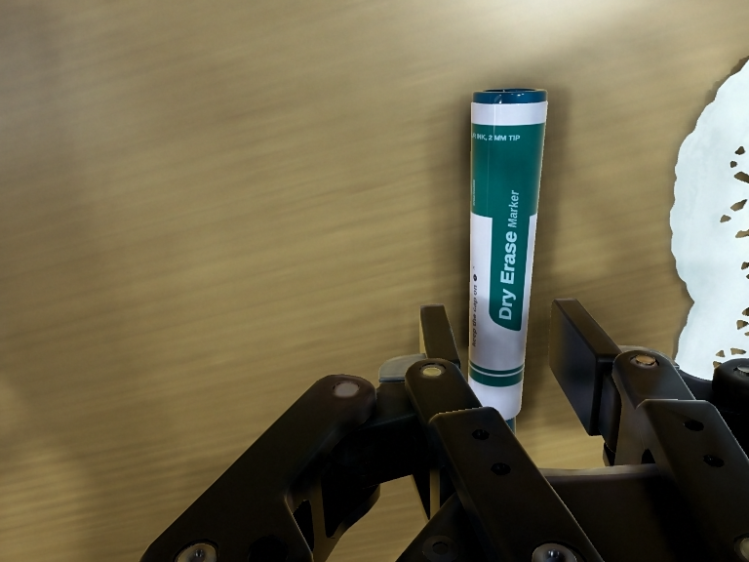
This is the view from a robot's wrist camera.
| fingertip centering move for the spot at (399, 262) (meters; count right and down as positive) | (-0.028, -0.017) |
| fingertip-to-spot at (626, 170) lateral offset (meters; positive means right) | 0.037 |
| the spot at (160, 150) lateral offset from the fingertips (meters; positive means right) | -0.097 |
| wrist image vertical delta from the tool axis to the spot at (626, 170) (meters; positive means down) | -0.045 |
| Wrist camera up/down from the gripper's centerline toward the spot at (160, 150) | up |
| measured depth of the spot at (399, 262) (meters) | 0.179 |
